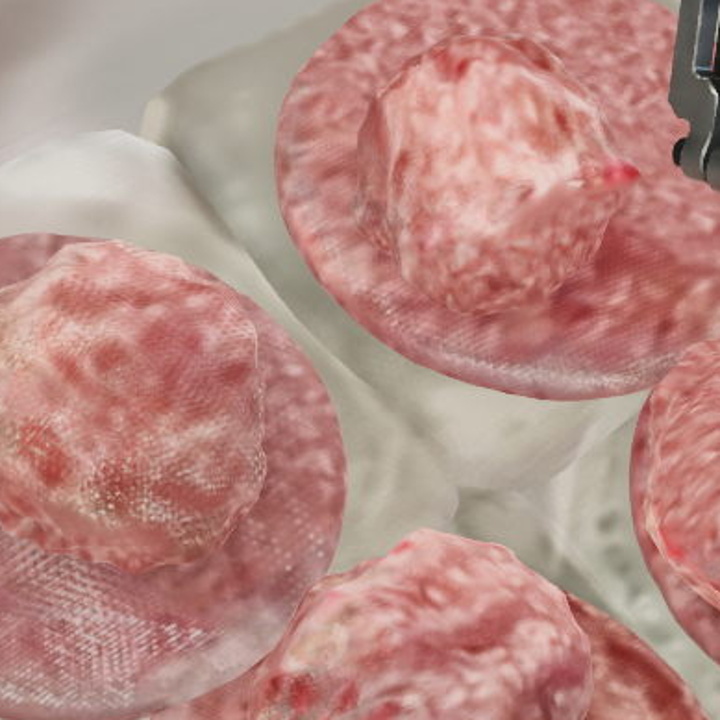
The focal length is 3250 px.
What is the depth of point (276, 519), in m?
0.809
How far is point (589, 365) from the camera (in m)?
0.858
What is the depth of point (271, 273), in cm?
87.2
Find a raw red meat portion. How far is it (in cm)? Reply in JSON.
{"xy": [130, 382], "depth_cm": 77.1}
